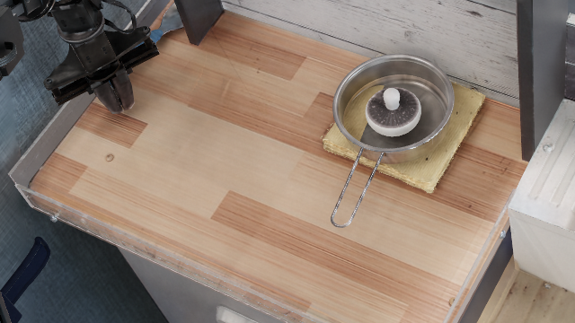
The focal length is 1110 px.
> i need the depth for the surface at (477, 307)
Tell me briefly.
Close to 89.8 cm.
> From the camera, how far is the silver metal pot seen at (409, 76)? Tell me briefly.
Somewhere near 95.0 cm.
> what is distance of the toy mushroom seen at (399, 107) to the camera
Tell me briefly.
Approximately 90.9 cm.
